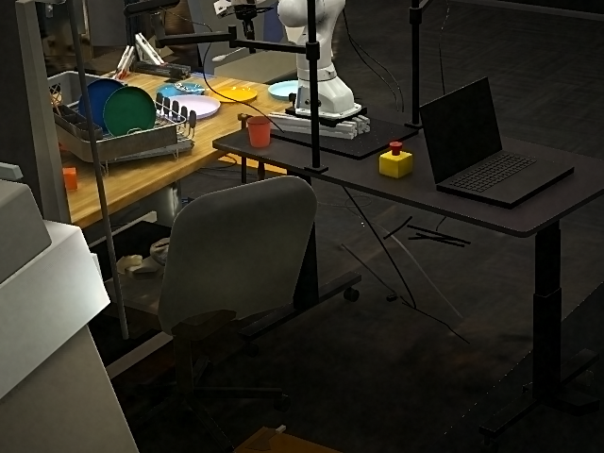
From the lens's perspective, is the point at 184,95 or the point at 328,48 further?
the point at 184,95

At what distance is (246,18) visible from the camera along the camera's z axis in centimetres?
463.7

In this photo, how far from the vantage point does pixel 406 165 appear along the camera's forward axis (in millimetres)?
4061

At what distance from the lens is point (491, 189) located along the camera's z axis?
3900 millimetres

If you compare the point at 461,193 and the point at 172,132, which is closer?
the point at 461,193

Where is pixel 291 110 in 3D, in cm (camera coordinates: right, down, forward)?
(-3.5, -37.3, 444.3)

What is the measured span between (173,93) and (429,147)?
141.6cm

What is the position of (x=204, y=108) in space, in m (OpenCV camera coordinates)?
(-0.346, -0.419, 4.875)

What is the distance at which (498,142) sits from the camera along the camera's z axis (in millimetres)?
4173

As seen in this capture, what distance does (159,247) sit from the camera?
415.7 cm

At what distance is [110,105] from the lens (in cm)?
442.4

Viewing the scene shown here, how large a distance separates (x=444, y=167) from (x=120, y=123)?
111.7 cm

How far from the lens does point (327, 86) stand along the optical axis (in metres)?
4.372

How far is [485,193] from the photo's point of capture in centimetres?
386.9

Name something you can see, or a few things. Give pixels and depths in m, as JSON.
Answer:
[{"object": "red plastic cup", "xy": [262, 139], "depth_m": 4.329}, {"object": "stop button", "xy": [396, 159], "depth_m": 4.033}, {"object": "laptop", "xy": [469, 128], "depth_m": 4.065}, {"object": "grey dish rack", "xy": [122, 145], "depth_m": 4.280}]

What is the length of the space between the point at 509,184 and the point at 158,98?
1311mm

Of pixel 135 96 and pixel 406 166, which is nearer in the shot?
pixel 406 166

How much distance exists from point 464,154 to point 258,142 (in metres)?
0.682
